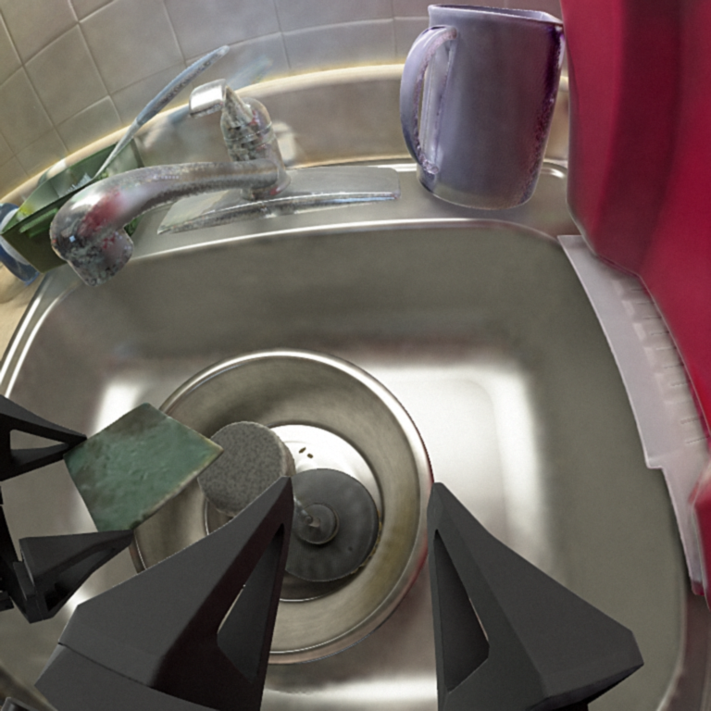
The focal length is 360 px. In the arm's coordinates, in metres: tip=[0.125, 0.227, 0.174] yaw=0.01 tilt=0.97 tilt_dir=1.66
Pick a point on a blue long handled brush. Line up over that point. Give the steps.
Blue long handled brush: at (200, 65)
Spot straight below the gripper: (385, 531)
Gap right in the image ≈ -0.147 m
Gap up in the image ≈ 0.309 m
Image right, in the arm's axes = (cos(yaw), sin(yaw)) = (cos(0.01), sin(0.01)) = (1.000, 0.010)
Image up, in the arm's axes = (-sin(yaw), cos(yaw)) = (-0.010, 1.000)
Move = gap right × image right + gap up × image up = -0.147 × (1.000, 0.010) + 0.309 × (-0.010, 1.000) = (-0.150, 0.308) m
Target = tip + move = (0.125, 0.227) + (-0.150, 0.308) = (-0.025, 0.535) m
Distance to move = √((-0.150)² + 0.308²) = 0.343 m
Already lined up (within 0.02 m)? 0.343 ≥ 0.02, so no
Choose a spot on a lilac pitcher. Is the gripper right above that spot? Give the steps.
Lilac pitcher: at (486, 48)
Spot straight below the gripper: (385, 531)
Gap right in the image ≈ 0.076 m
Gap up in the image ≈ 0.221 m
Image right, in the arm's axes = (cos(yaw), sin(yaw)) = (cos(0.01), sin(0.01)) = (1.000, 0.010)
Image up, in the arm's axes = (-sin(yaw), cos(yaw)) = (-0.010, 1.000)
Move = gap right × image right + gap up × image up = 0.076 × (1.000, 0.010) + 0.221 × (-0.010, 1.000) = (0.074, 0.222) m
Target = tip + move = (0.125, 0.227) + (0.074, 0.222) = (0.199, 0.449) m
Distance to move = √(0.074² + 0.222²) = 0.234 m
Lined up (within 0.02 m)? 0.234 ≥ 0.02, so no
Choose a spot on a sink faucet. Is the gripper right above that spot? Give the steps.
Sink faucet: at (242, 123)
Spot straight below the gripper: (385, 531)
Gap right in the image ≈ -0.100 m
Gap up in the image ≈ 0.248 m
Image right, in the arm's axes = (cos(yaw), sin(yaw)) = (cos(0.01), sin(0.01)) = (1.000, 0.010)
Image up, in the arm's axes = (-sin(yaw), cos(yaw)) = (-0.010, 1.000)
Move = gap right × image right + gap up × image up = -0.100 × (1.000, 0.010) + 0.248 × (-0.010, 1.000) = (-0.102, 0.247) m
Target = tip + move = (0.125, 0.227) + (-0.102, 0.247) = (0.023, 0.474) m
Distance to move = √((-0.102)² + 0.247²) = 0.267 m
Lined up (within 0.02 m)? 0.267 ≥ 0.02, so no
